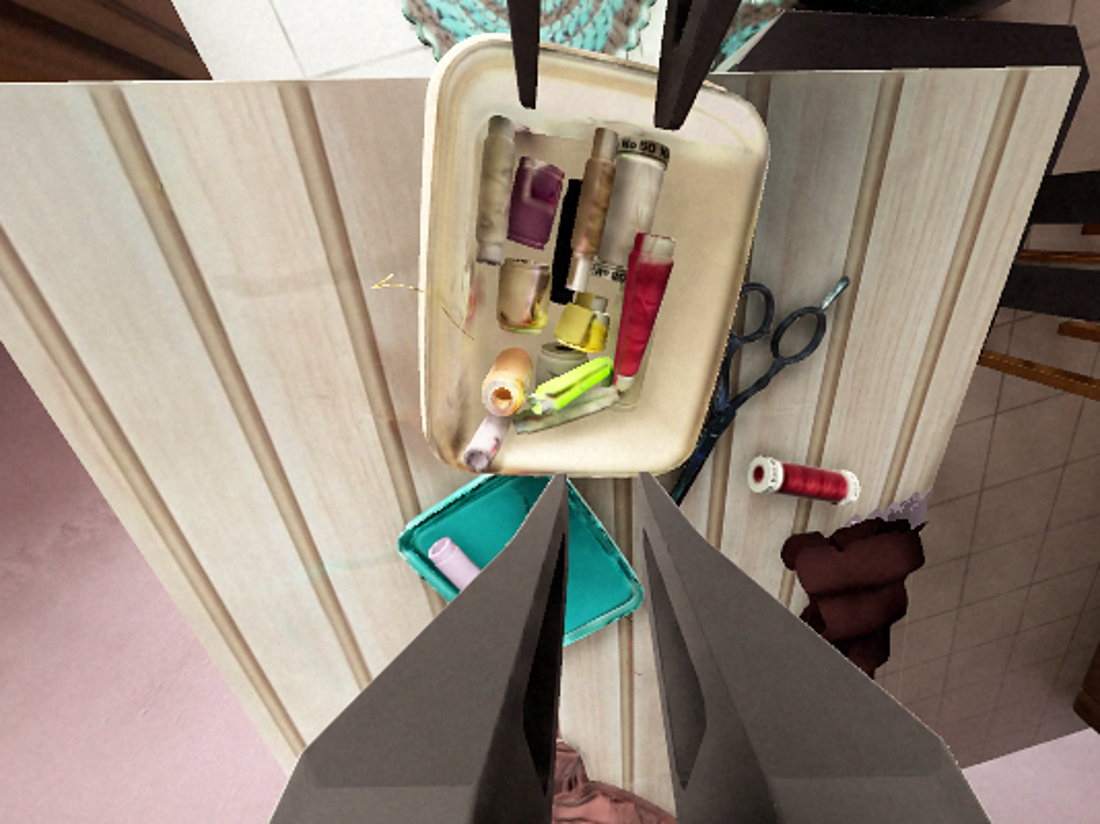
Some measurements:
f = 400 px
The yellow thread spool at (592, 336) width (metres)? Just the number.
0.020
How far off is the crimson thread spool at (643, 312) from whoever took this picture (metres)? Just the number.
0.149
